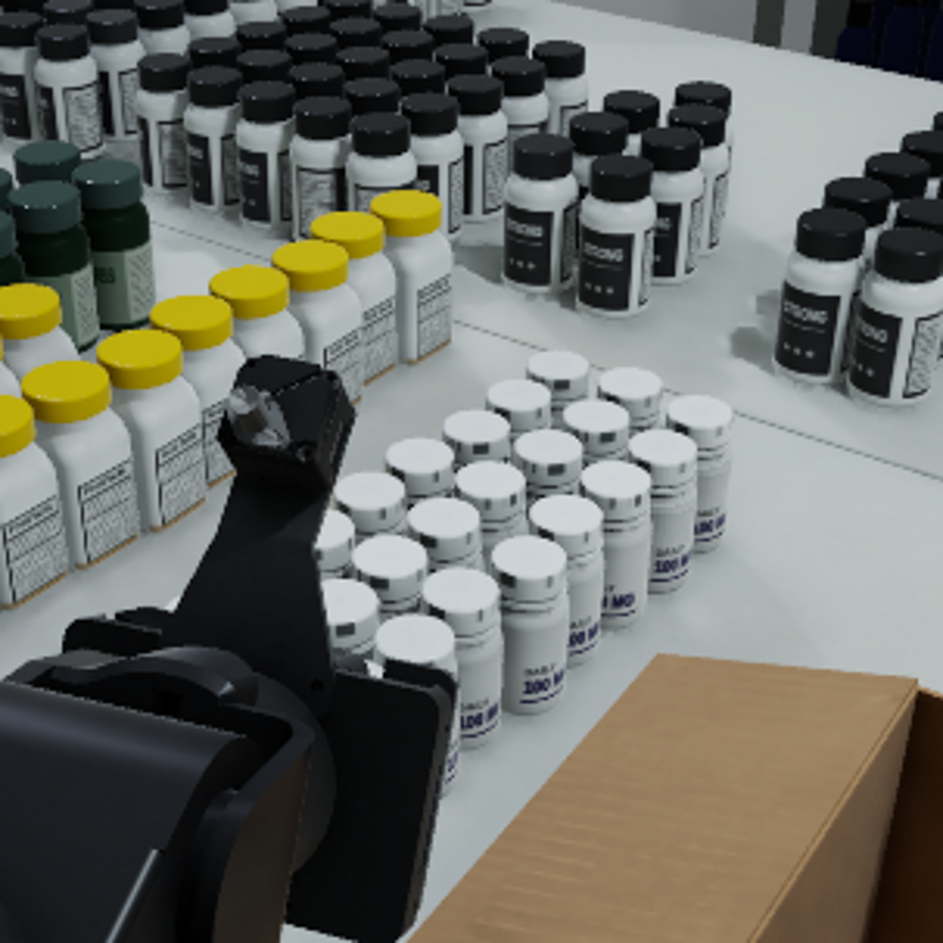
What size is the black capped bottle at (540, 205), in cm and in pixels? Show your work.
Physical size ≈ 10.7 cm
Edge pixels: (537, 294), (543, 133)
Size in pixels = √((543 − 537)² + (294 − 133)²) = 161 px
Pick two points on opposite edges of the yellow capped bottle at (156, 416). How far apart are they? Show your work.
Physical size ≈ 10.6 cm
Edge pixels: (134, 330), (183, 519)
Size in pixels = √((183 − 134)² + (519 − 330)²) = 195 px
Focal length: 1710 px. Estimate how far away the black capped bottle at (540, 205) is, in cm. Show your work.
Depth = focal length × physical size / size in pixels = 1710 × 10.7 / 161 = 113.6 cm
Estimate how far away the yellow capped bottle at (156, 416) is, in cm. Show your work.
Depth = focal length × physical size / size in pixels = 1710 × 10.6 / 195 = 93.0 cm
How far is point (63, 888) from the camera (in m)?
0.312
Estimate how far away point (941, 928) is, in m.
0.605
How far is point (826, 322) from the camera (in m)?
1.033
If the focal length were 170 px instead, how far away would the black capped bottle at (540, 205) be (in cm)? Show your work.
Depth = focal length × physical size / size in pixels = 170 × 10.7 / 161 = 11.3 cm
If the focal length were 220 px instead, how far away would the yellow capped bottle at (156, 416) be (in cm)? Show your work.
Depth = focal length × physical size / size in pixels = 220 × 10.6 / 195 = 12.0 cm
